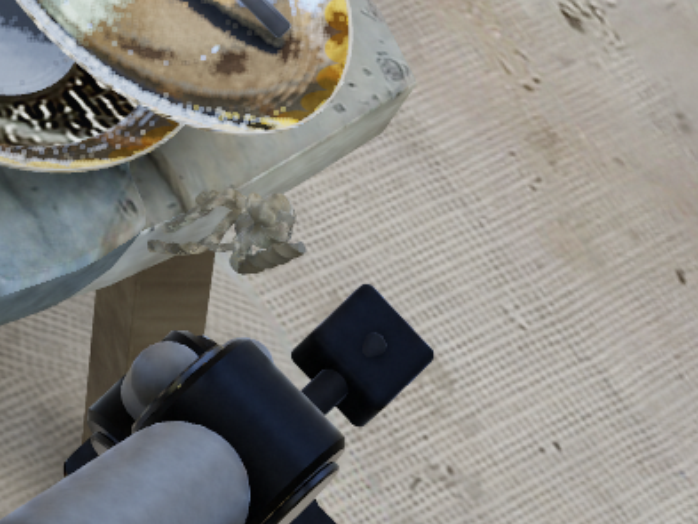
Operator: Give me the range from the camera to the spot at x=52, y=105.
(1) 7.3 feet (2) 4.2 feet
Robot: 1
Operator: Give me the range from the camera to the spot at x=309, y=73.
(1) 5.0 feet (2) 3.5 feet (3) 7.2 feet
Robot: 3
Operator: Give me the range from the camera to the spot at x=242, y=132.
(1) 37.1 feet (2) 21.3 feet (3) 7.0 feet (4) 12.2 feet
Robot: 3
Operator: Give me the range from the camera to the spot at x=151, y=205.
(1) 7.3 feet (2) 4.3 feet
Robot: 1
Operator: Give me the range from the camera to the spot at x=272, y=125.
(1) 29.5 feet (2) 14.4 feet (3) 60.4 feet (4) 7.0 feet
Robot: 4
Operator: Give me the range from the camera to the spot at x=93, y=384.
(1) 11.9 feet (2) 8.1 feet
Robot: 2
